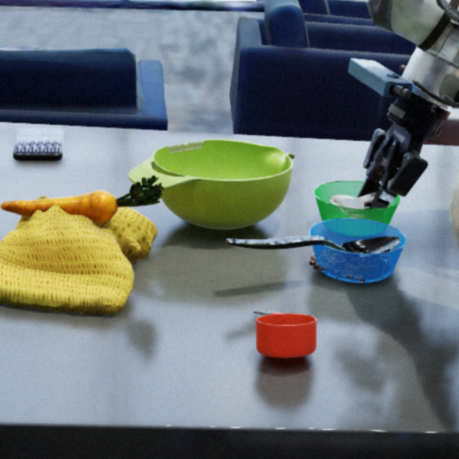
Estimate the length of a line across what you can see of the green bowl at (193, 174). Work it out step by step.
Real size ≈ 20.2 cm
Opposite edges: (129, 171), (286, 193)
Apparent size = sqrt((286 - 129)^2 + (193 - 171)^2) = 159 px
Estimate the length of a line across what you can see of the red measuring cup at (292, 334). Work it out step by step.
Real size ≈ 5.9 cm
Opposite edges: (256, 334), (316, 334)
Apparent size = 316 - 256 = 60 px
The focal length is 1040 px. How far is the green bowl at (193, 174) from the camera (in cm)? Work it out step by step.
Distance from the camera = focal length * real size / apparent size = 1040 * 20.2 / 159 = 132.1 cm
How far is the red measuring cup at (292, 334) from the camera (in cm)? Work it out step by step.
Distance from the camera = focal length * real size / apparent size = 1040 * 5.9 / 60 = 102.3 cm
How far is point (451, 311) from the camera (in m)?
1.192
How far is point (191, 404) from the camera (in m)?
0.953
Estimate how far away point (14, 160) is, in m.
1.590
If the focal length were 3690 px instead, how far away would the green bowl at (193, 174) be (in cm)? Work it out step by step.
Distance from the camera = focal length * real size / apparent size = 3690 * 20.2 / 159 = 468.8 cm
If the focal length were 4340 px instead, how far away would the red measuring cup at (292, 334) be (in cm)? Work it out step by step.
Distance from the camera = focal length * real size / apparent size = 4340 * 5.9 / 60 = 426.8 cm
